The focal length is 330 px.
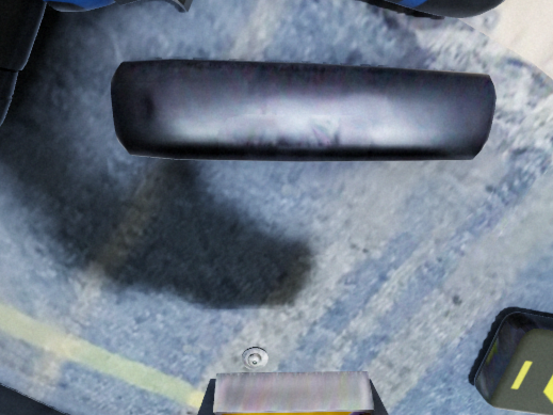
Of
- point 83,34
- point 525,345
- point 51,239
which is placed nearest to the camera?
point 83,34

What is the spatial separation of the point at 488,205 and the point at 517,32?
0.088 metres

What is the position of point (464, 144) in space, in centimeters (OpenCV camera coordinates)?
(8.9, -3.0, 15.9)

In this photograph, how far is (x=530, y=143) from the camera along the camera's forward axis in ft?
0.590

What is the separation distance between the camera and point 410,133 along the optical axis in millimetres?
154

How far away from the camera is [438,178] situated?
0.598 feet

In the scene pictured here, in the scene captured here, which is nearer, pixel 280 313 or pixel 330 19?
pixel 330 19

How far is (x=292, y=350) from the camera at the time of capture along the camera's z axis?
210 millimetres

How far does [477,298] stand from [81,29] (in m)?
0.259

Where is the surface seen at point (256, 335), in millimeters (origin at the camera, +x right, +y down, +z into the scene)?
(-13, 78, 205)

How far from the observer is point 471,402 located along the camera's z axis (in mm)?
234

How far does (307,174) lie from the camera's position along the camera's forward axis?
0.176 m

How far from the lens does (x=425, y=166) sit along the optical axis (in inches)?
7.07

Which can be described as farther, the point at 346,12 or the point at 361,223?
the point at 361,223

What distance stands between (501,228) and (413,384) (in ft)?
0.381

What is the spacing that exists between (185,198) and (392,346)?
0.516 feet

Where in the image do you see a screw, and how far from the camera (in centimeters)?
(255, 362), 20.8 centimeters

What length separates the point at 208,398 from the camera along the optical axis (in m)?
0.118

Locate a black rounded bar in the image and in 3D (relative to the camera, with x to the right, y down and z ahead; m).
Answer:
(206, 96), at (-0.030, -0.048, 0.142)
